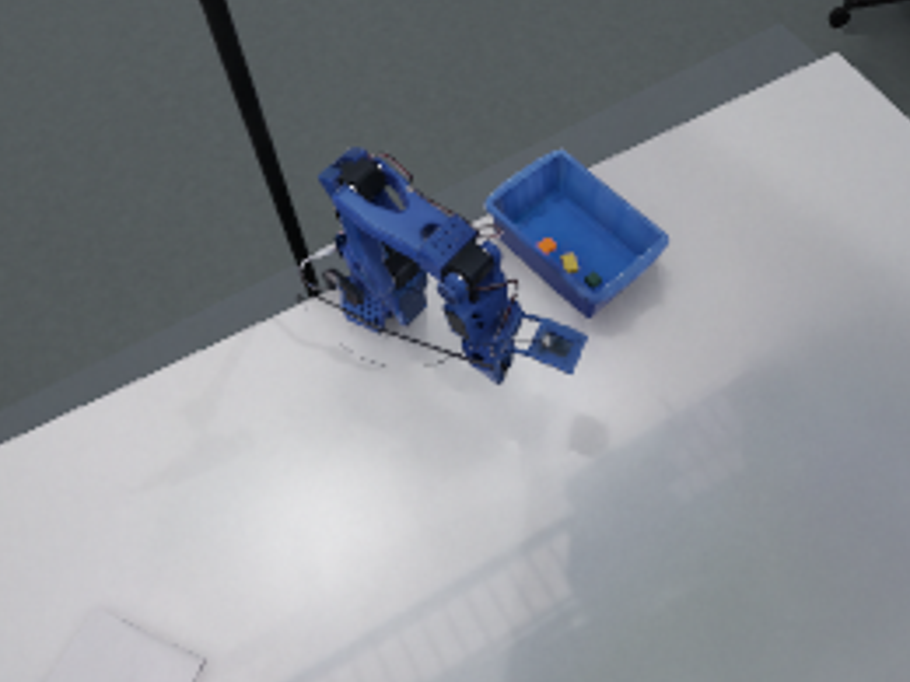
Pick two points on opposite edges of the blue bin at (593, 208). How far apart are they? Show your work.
Physical size ≈ 14.2 cm
Edge pixels: (532, 269), (612, 188)
Size in the image = √((612 − 532)² + (269 − 188)²) = 114 px
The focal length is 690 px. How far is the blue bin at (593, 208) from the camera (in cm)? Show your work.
Depth = focal length × physical size / size in the image = 690 × 14.2 / 114 = 85.9 cm
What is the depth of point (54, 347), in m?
1.70
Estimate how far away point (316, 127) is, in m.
1.96
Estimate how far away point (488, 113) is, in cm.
196.8
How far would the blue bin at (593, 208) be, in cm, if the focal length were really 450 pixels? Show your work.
Depth = focal length × physical size / size in the image = 450 × 14.2 / 114 = 56.1 cm
